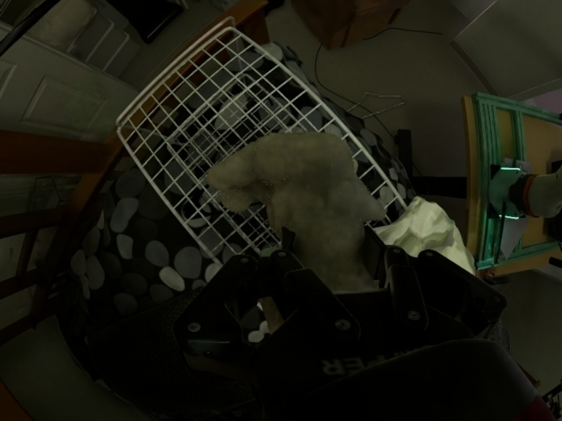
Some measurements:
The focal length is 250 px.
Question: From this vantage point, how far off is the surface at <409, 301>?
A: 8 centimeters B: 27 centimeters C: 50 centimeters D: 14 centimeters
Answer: A

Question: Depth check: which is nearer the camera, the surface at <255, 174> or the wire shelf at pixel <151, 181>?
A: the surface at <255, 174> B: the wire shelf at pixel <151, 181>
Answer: A

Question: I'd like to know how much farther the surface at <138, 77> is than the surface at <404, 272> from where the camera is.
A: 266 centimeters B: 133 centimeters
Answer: B

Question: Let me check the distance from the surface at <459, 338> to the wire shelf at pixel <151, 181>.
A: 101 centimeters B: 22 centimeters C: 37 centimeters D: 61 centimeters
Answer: C

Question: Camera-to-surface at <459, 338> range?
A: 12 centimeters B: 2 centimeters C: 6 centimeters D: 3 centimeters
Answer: C

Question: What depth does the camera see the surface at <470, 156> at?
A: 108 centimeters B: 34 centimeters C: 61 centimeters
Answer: C

